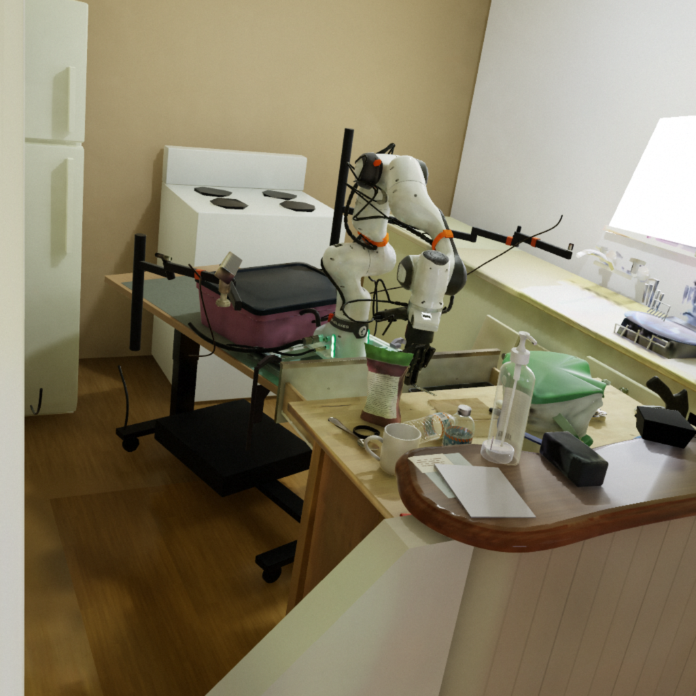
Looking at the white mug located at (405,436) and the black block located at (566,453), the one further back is the white mug.
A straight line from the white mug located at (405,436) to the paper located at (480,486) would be thirty-seven centimetres long.
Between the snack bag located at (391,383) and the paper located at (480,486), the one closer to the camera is the paper.
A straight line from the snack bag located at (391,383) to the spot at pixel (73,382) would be two hundred five centimetres long.
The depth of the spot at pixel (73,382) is three hundred fifty-six centimetres.
